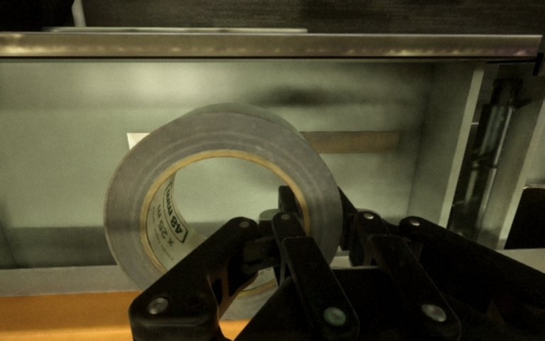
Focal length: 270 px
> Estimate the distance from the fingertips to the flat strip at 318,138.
About 15.5 centimeters.
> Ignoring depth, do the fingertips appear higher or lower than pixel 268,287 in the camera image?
Higher.
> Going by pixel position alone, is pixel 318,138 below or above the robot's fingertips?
Above.
